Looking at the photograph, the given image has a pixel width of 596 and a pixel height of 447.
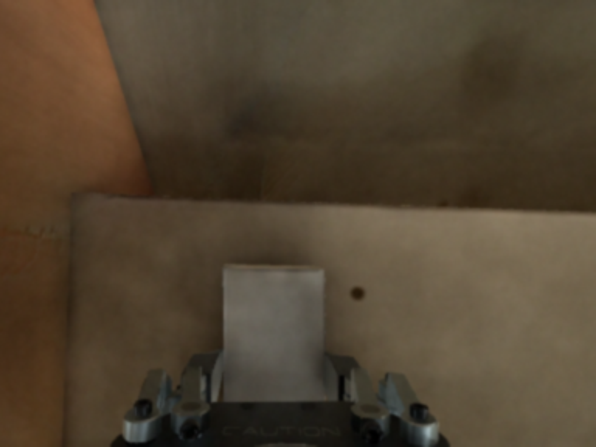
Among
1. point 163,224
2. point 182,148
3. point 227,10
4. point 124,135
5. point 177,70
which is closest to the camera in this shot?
point 163,224

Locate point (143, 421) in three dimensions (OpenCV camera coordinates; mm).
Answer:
(-41, 53, 101)

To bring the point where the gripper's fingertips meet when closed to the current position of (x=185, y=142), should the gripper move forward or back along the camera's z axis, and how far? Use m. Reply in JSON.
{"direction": "forward", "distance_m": 0.112}

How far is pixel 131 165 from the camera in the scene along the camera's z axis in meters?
0.322

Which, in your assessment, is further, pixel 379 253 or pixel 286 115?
pixel 286 115

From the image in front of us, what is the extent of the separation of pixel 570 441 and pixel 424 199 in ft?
0.677

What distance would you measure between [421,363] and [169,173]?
0.866 feet

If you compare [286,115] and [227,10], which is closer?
[227,10]

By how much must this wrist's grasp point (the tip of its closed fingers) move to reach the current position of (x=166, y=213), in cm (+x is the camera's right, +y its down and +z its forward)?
(-6.7, -8.1, 1.5)

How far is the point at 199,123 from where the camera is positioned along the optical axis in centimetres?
32.1

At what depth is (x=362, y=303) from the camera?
23.8cm

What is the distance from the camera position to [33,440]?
211 mm

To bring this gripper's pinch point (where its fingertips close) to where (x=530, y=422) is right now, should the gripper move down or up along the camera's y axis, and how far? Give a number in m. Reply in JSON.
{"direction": "down", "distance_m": 0.041}

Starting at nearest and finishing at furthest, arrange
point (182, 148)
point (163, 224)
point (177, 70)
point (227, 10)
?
point (163, 224)
point (227, 10)
point (177, 70)
point (182, 148)

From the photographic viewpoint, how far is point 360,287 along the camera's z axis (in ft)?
0.781

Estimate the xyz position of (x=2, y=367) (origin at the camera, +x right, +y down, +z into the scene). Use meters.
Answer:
(-0.149, 0.072, 0.185)

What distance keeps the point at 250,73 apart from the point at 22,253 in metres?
0.193

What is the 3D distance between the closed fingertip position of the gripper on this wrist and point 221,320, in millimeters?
39

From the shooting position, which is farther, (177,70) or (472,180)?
(472,180)

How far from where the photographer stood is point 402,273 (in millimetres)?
238

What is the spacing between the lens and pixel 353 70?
0.287 meters

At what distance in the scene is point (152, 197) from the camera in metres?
0.238

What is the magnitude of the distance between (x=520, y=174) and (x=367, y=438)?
0.317 m

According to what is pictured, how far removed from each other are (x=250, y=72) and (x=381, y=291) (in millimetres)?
182

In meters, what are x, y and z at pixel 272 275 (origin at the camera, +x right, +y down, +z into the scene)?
(-0.014, 0.027, 0.204)

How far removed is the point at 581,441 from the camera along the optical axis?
0.238 meters

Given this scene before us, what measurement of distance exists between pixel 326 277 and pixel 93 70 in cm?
21.0
